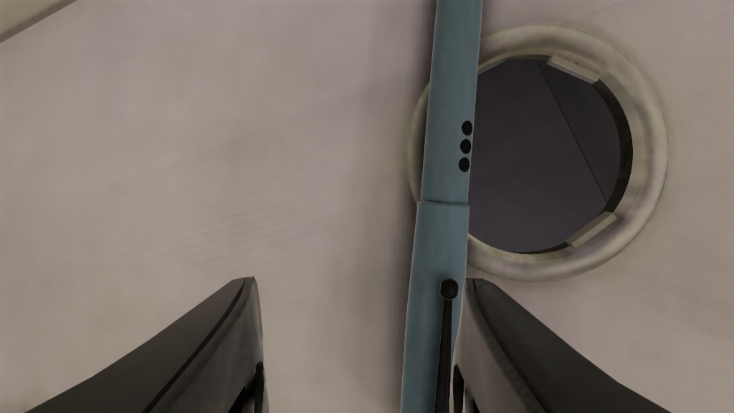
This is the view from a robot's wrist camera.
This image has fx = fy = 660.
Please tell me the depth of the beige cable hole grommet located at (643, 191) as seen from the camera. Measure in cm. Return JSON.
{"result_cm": 18}

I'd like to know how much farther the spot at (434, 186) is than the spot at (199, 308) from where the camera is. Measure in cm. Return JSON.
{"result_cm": 9}

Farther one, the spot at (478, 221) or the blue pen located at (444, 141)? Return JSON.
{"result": "spot at (478, 221)"}

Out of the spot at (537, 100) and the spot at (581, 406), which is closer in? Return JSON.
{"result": "spot at (581, 406)"}

